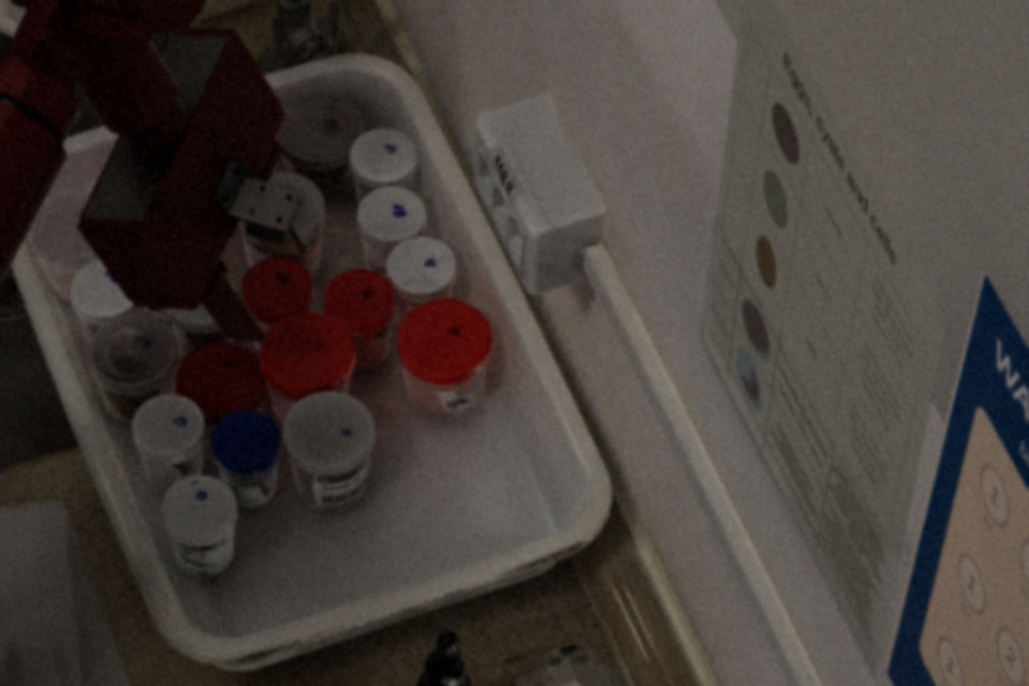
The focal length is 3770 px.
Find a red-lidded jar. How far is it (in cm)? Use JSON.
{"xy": [462, 397], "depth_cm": 224.5}
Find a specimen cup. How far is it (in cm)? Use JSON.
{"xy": [200, 564], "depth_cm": 218.8}
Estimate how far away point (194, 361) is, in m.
2.235
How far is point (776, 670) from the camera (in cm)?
200.7
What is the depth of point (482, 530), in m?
2.221
